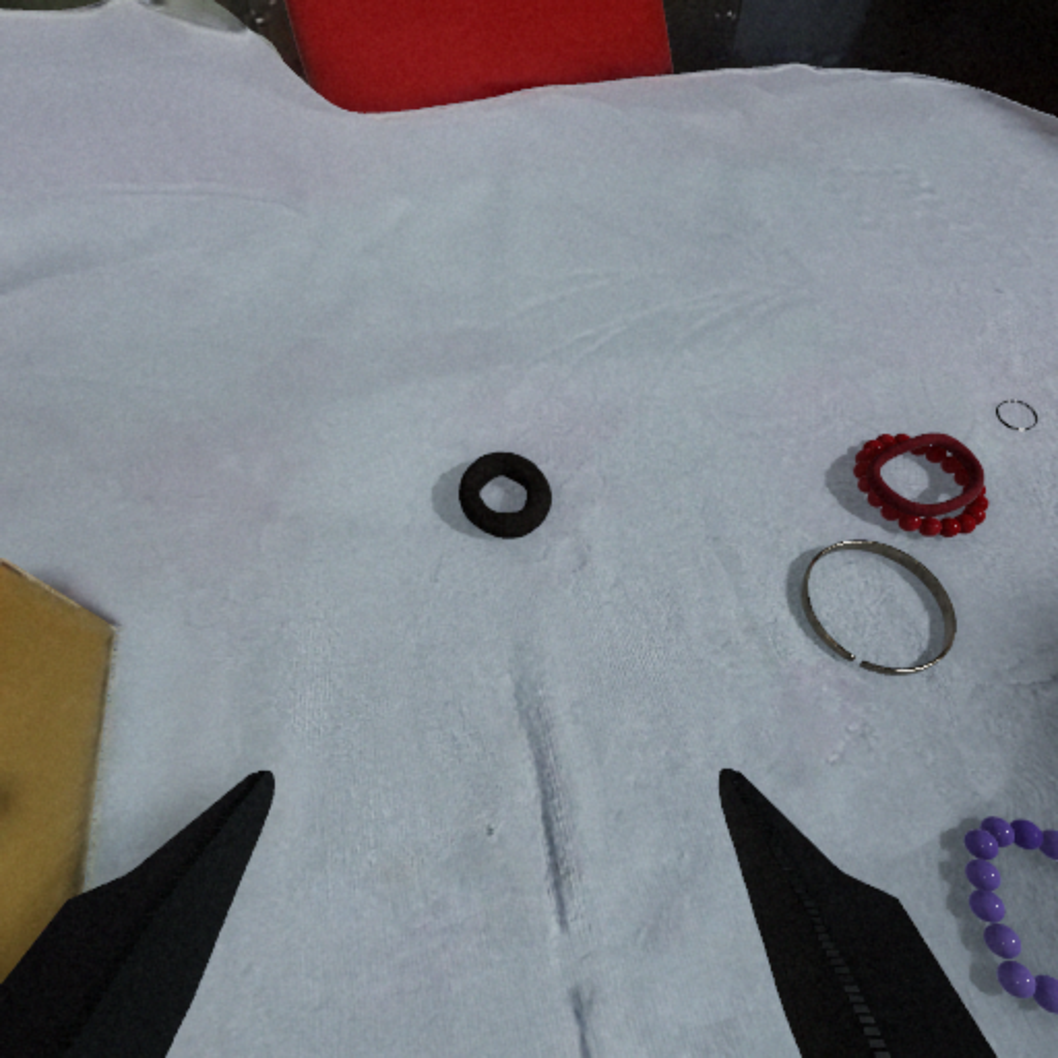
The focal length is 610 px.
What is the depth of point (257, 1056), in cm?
19.1
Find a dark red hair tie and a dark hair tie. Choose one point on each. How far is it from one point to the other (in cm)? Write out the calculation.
Dark red hair tie: pixel (947, 505), depth: about 28.4 cm
Dark hair tie: pixel (494, 521), depth: about 29.0 cm
Gap in the image plane: about 21.2 cm
Depth gap = 29.0 - 28.4 = 0.6 cm
Distance = sqrt(gap in the image plane^2 + depth gap^2) = sqrt(21.2^2 + 0.6^2) = 21.2 cm
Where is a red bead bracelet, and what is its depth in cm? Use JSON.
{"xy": [972, 513], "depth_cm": 29.6}
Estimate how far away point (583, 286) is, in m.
0.400
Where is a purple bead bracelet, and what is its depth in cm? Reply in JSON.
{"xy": [992, 908], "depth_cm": 20.2}
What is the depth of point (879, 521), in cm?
30.4
